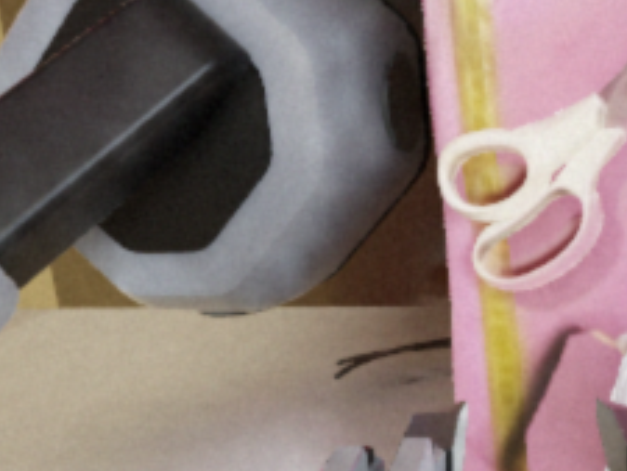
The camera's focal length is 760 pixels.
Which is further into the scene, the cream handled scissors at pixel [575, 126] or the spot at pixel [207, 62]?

spot at pixel [207, 62]

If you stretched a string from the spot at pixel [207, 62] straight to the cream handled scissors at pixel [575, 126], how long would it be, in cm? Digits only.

60.5

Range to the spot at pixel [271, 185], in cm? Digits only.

96.9

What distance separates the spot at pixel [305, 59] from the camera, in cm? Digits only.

91.9

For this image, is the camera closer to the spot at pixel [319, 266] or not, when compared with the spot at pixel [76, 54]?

No

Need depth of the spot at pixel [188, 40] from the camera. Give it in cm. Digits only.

89.6

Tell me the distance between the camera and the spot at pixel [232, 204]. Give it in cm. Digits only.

99.4

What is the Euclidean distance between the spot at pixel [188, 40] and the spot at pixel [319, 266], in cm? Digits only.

35.7

